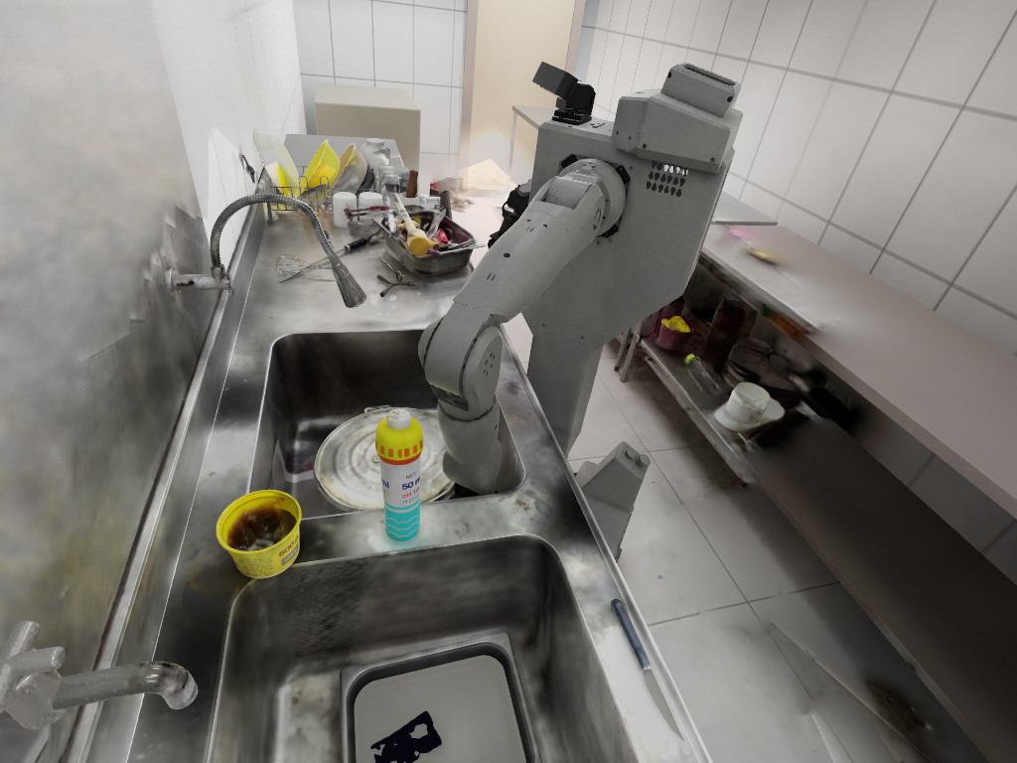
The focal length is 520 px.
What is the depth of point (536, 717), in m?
0.990
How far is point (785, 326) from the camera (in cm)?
178.4
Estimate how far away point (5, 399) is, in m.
0.486
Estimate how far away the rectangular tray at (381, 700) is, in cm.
92.9
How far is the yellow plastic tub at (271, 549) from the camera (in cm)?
83.2
